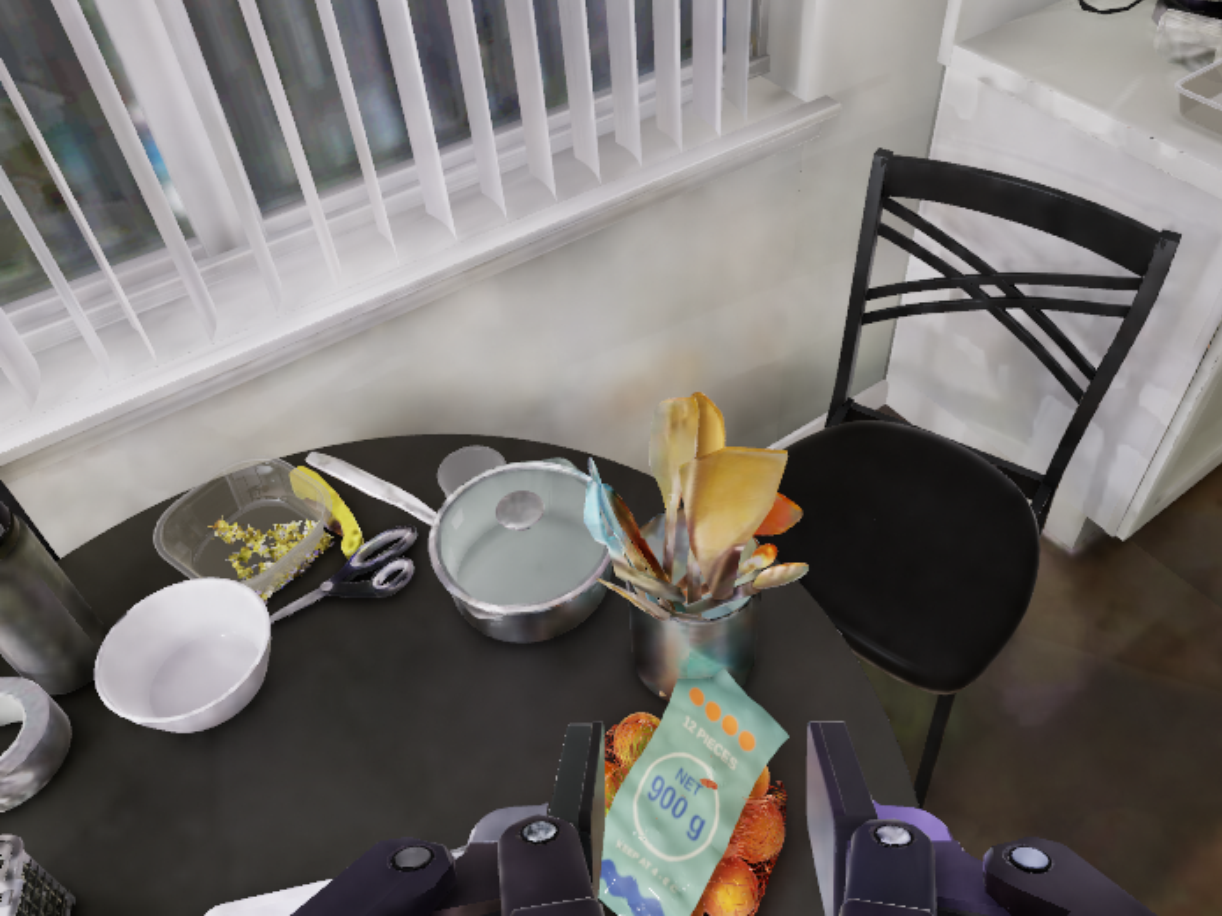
<question>Do you know how wide the white bowl @ <192, 637> is?</question>
<answer>0.165 m</answer>
<question>Which has more distance from the camera: the clear plastic container @ <252, 547> or the light wooden turner @ <674, 438>?</question>
<answer>the clear plastic container</answer>
<question>Which is closest to the camera between the chair @ <895, 581> and the white bowl @ <192, 637>?</question>
<answer>the white bowl</answer>
